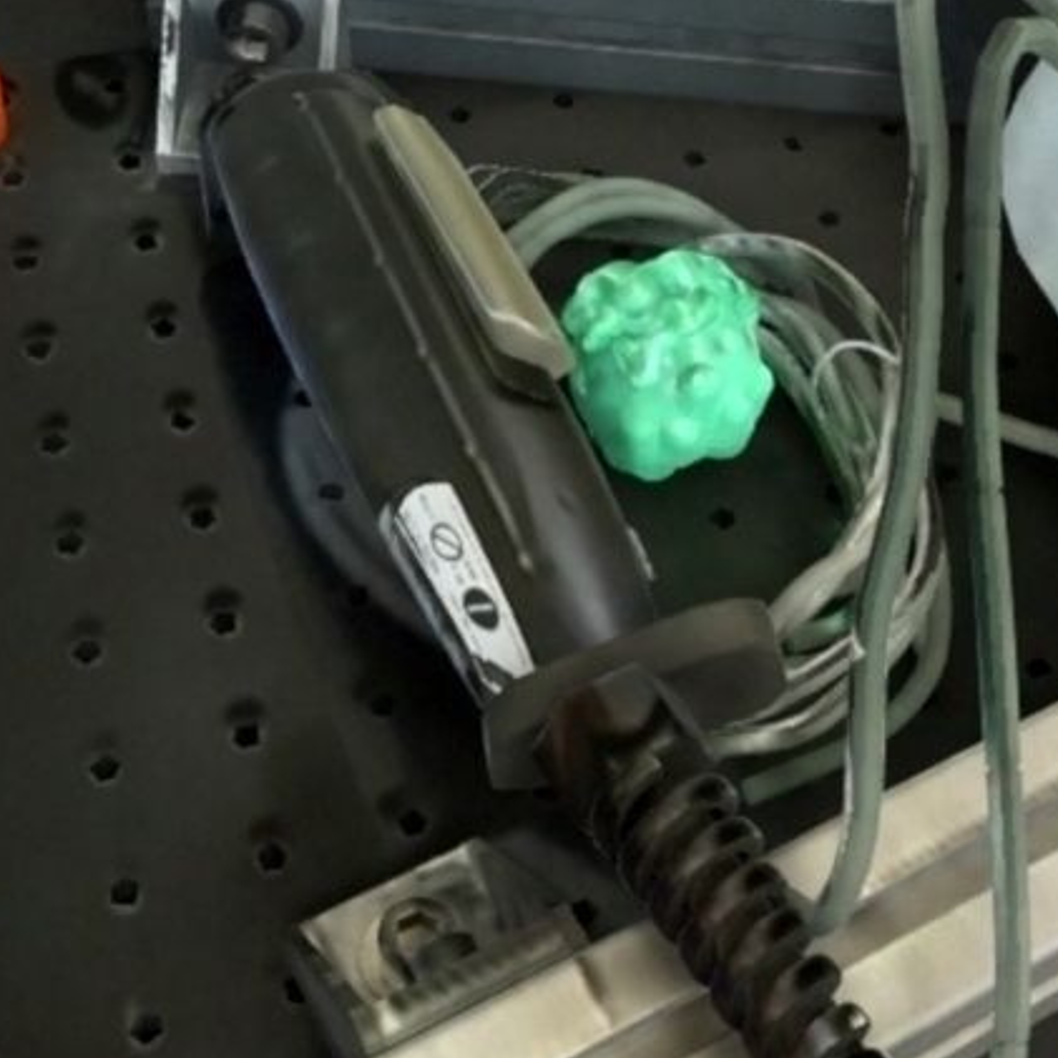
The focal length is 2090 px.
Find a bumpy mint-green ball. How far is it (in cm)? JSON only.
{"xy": [699, 383], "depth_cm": 40.4}
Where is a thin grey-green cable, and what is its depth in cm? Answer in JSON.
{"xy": [1003, 848], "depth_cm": 29.8}
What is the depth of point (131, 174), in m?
0.473
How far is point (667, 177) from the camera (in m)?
0.495
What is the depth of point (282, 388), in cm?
44.1
